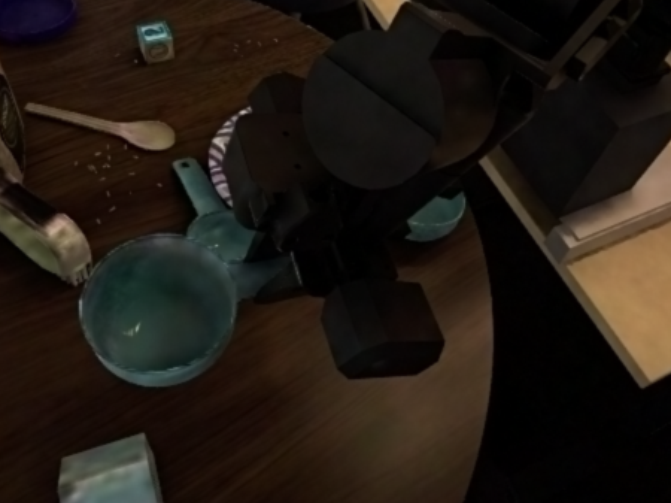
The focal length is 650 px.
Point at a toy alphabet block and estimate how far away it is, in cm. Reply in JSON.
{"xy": [152, 33], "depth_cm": 68.2}
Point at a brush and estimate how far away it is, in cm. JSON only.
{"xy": [26, 215], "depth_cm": 49.4}
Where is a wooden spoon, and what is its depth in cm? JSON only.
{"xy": [152, 138], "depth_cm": 63.4}
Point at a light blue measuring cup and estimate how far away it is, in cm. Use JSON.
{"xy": [181, 294], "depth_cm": 43.7}
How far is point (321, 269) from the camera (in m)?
0.34
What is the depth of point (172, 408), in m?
0.48
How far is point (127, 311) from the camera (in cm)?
42.3
